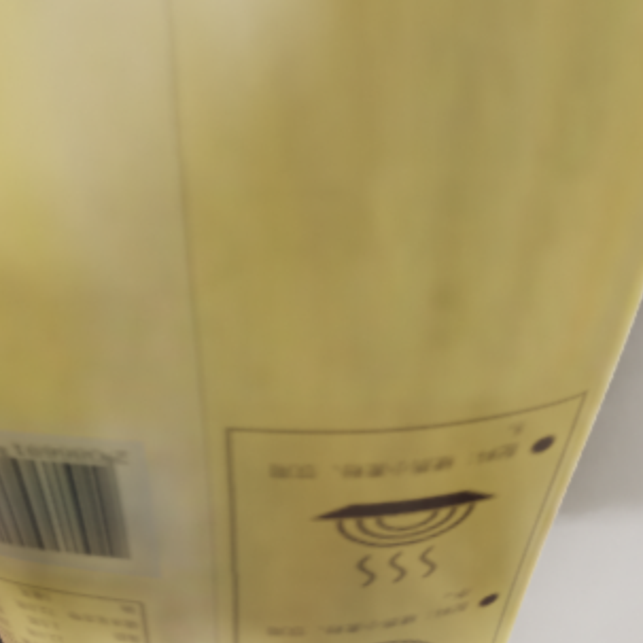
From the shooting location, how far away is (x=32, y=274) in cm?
7.2

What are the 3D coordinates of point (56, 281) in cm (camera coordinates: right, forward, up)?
(-2.4, 7.2, 0.4)

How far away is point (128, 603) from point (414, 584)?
39mm

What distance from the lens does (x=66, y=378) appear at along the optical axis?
80 millimetres

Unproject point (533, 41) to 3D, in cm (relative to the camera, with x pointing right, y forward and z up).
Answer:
(1.5, 6.0, 2.0)

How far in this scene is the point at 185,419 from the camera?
8.3 centimetres

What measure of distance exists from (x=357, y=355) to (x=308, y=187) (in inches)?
0.74

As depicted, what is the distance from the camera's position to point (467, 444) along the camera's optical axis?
8.8cm

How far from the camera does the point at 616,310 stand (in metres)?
0.082

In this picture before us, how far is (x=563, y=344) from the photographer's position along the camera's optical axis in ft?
0.267

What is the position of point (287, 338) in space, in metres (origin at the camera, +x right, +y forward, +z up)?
(-0.003, 0.075, -0.002)

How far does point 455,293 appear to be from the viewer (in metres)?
0.073

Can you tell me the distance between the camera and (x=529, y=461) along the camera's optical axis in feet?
0.306

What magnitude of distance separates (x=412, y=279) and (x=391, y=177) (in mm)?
10

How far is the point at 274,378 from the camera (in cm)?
7.9
